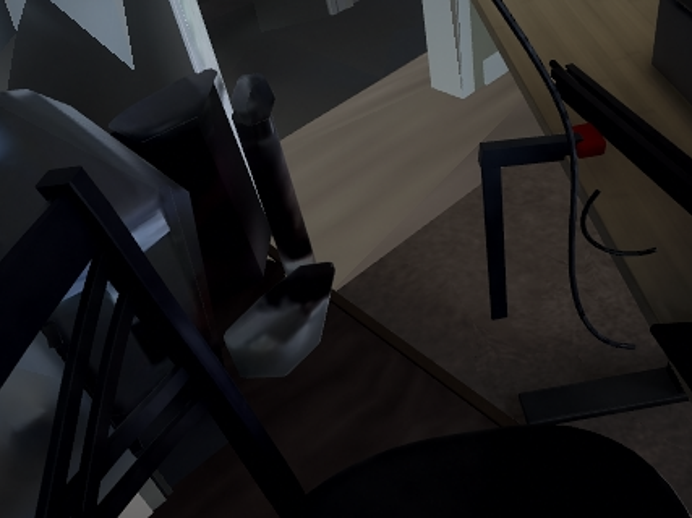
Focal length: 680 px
Query: The chair @ <31, 271> is how far from the camera (meters)?
Result: 0.55
Query: what depth is the spot at pixel <428, 339> at
Answer in meters.
Result: 1.54
Query: Of the spot at pixel <584, 389> and the spot at pixel <436, 327>, which one is farther from the camera?
Result: spot at pixel <436, 327>
Query: Ranking the spot at pixel <647, 340> and the spot at pixel <394, 467> by distance from the camera, which comes out farther?
Result: spot at pixel <647, 340>
